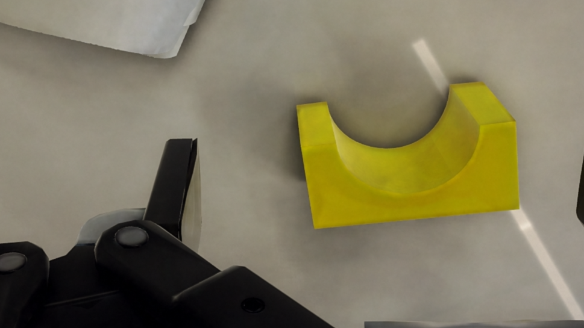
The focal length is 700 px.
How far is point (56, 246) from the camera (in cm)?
25.5
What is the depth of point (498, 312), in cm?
25.2
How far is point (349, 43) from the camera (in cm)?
22.4
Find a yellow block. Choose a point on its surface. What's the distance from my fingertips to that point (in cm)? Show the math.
Where the fingertips would meet: pixel (376, 151), depth ≈ 16.9 cm
Yellow block: pixel (437, 176), depth ≈ 20.7 cm
Ahead = object depth − fingertip depth = 20.7 − 16.9 = 3.8 cm
Right of the fingertips ≈ 2.7 cm
Down from the fingertips ≈ 1.2 cm
Total distance = √(ahead² + right² + down²) = √(3.8² + 2.7² + 1.2²) = 4.8 cm
